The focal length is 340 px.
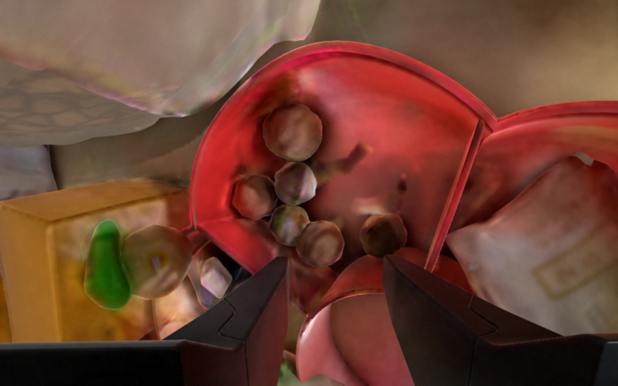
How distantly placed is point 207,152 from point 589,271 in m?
0.164

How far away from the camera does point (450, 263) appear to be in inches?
6.39

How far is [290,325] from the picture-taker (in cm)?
21.7

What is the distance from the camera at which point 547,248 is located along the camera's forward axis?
0.125 metres

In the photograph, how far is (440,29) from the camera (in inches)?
6.16

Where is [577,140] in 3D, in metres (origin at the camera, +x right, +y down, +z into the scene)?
(0.106, -0.021, 0.134)

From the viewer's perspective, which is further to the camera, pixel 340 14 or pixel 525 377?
pixel 340 14

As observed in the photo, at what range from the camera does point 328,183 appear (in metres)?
0.186

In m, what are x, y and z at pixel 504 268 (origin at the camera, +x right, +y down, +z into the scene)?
(0.074, 0.028, 0.128)

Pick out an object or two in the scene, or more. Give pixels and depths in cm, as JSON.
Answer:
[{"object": "walnut", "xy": [293, 182], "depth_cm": 17.2}]

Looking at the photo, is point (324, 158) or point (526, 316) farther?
point (324, 158)

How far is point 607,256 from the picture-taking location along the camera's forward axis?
0.125 metres

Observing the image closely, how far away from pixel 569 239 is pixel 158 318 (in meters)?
0.212

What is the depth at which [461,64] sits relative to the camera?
0.156m

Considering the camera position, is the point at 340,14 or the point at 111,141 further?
the point at 111,141

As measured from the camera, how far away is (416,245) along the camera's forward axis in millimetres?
173

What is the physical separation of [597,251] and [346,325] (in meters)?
0.126

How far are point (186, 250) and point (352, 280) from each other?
0.083 m
